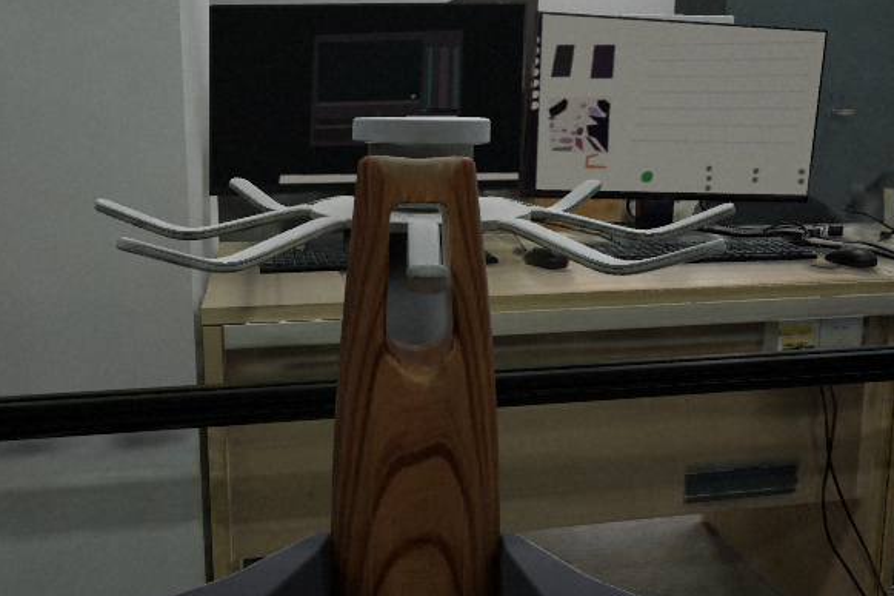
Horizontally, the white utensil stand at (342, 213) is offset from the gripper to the left.
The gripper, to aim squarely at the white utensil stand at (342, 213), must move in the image up.
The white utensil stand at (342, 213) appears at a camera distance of 153 mm.
